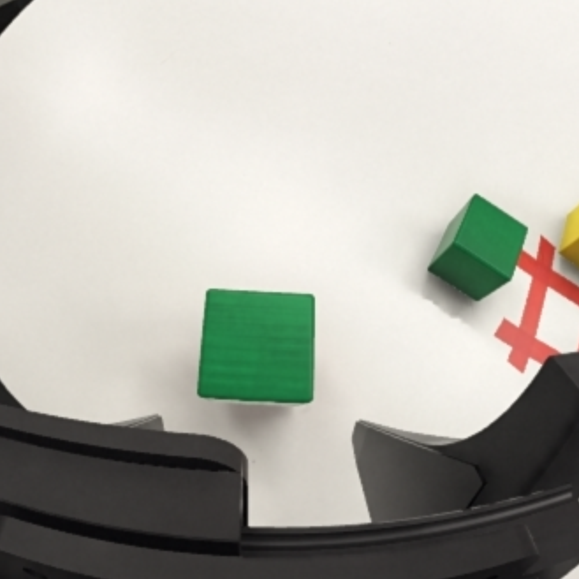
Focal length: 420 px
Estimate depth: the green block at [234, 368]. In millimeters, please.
177mm
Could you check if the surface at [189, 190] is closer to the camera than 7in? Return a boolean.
False
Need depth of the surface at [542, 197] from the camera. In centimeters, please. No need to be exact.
34cm
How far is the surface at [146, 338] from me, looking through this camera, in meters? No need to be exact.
0.28m
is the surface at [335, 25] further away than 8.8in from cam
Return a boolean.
True
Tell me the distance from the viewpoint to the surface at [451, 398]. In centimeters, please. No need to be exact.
28cm
